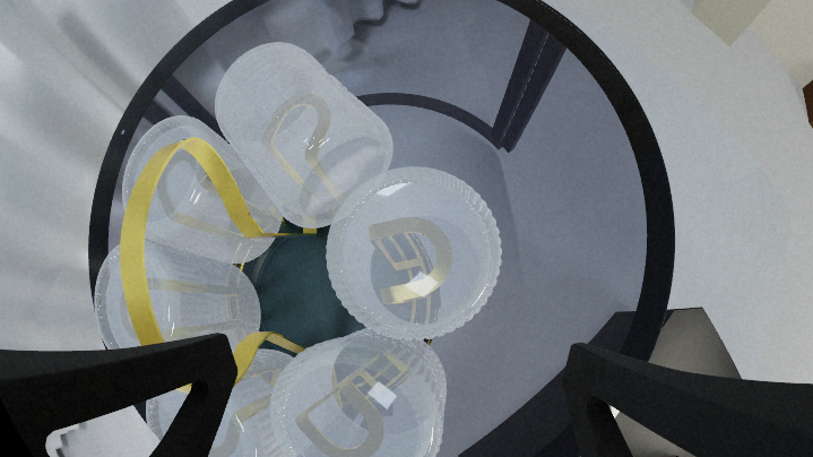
I need to move sideways to line up with point (322, 320), and the move is 8.2 centimetres to the left.
In the wrist camera view, aligning the jaws with point (137, 197) takes a move of 8.7 centimetres to the left and 4.2 centimetres up.
In the gripper frame, the vertical correction needed to align with the clear glass at (398, 247) is 1.5 centimetres up.
Projected onto the approach axis, the distance from the fingertips to point (137, 197) comes to 1.3 centimetres.
The scene depth at the clear glass at (398, 247) is 12.4 centimetres.
I need to move sideways to line up with point (293, 346), and the move is 7.4 centimetres to the left.
The distance from the camera to point (293, 346) is 17.5 centimetres.
